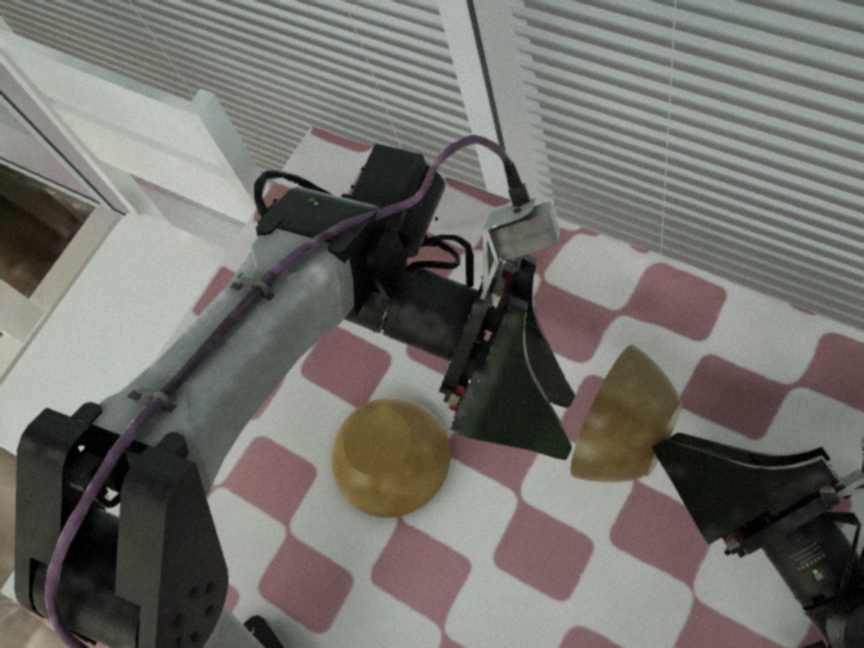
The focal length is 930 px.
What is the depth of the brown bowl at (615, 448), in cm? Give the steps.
Real size ≈ 10.3 cm
Edge pixels: (602, 482), (657, 364)
Size in pixels = √((657 - 602)² + (482 - 364)²) = 130 px
Depth = focal length · real size / size in pixels = 930 · 10.3 / 130 = 73.7 cm
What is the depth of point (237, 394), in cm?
50.6
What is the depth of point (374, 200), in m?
0.663
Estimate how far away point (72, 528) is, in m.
0.437
